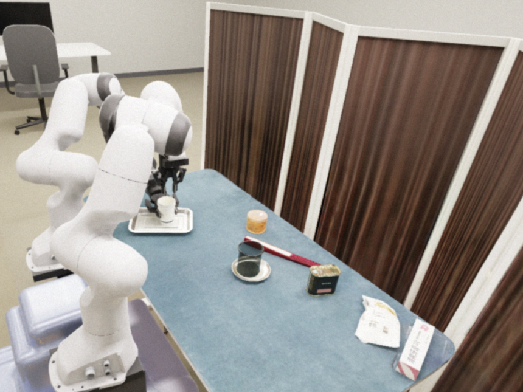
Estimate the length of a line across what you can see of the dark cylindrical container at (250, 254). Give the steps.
True span ≈ 12.8 cm
Endpoints: (249, 277), (251, 240)
Span in the image = √((251 − 249)² + (277 − 240)²) = 37 px
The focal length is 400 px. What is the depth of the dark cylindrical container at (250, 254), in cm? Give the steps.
Distance = focal length × true span ÷ span in the image = 400 × 12.8 ÷ 37 = 138.4 cm
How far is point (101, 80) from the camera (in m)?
1.320
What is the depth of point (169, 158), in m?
1.370
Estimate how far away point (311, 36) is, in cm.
183.9
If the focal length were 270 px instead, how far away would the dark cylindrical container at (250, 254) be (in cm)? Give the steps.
Distance = focal length × true span ÷ span in the image = 270 × 12.8 ÷ 37 = 93.4 cm
